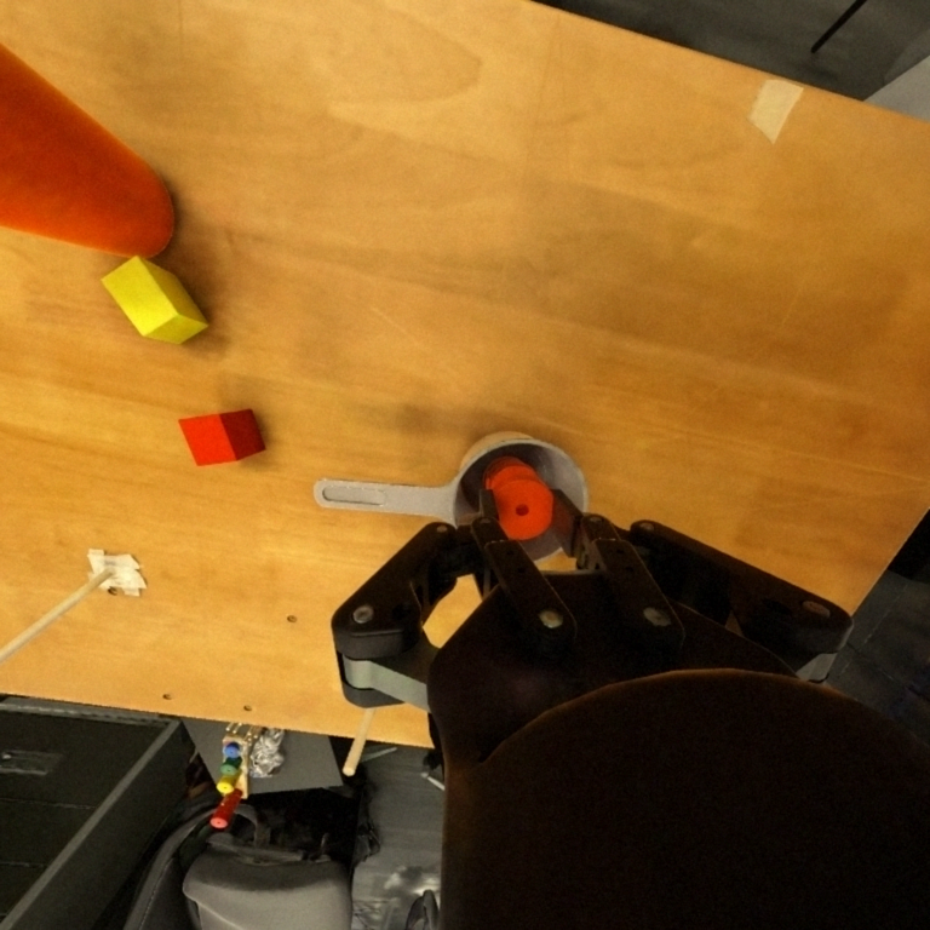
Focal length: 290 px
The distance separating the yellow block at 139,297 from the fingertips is 10.0 inches.
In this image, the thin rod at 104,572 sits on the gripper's left.
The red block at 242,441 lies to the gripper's left.
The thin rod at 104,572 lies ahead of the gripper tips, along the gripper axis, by 2.4 inches.
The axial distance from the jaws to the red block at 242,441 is 1.9 inches.
